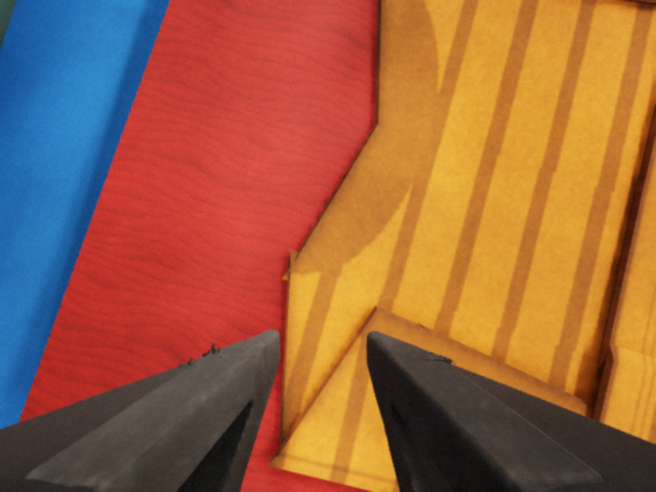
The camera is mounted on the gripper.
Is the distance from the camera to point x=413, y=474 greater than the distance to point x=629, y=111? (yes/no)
no
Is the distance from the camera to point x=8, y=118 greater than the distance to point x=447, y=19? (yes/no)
yes
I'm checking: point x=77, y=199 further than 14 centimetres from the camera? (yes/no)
yes
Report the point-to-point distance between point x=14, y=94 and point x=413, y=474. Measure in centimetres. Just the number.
31.7
